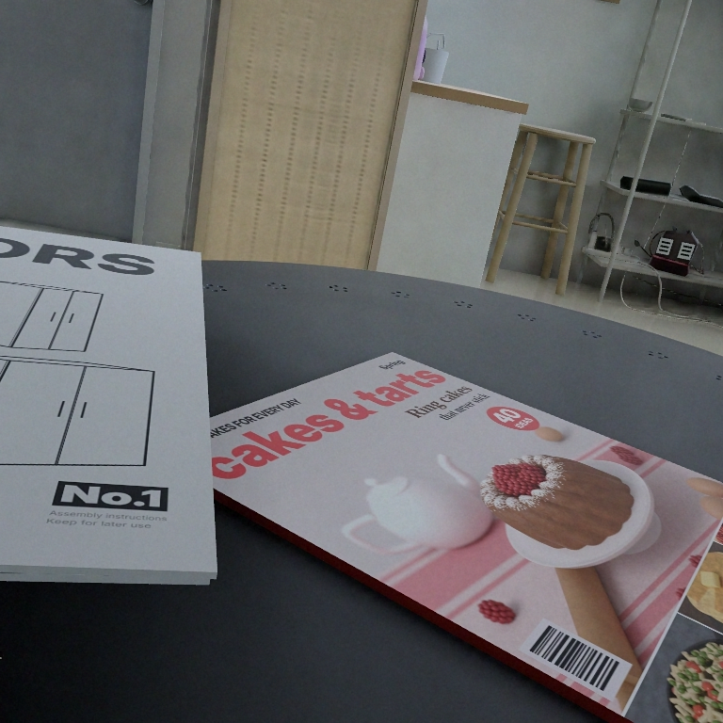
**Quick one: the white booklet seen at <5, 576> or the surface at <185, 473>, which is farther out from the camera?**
the surface at <185, 473>

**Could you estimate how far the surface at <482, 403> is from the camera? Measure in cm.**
46.5 centimeters

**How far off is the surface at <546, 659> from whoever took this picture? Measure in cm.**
26.4 centimeters

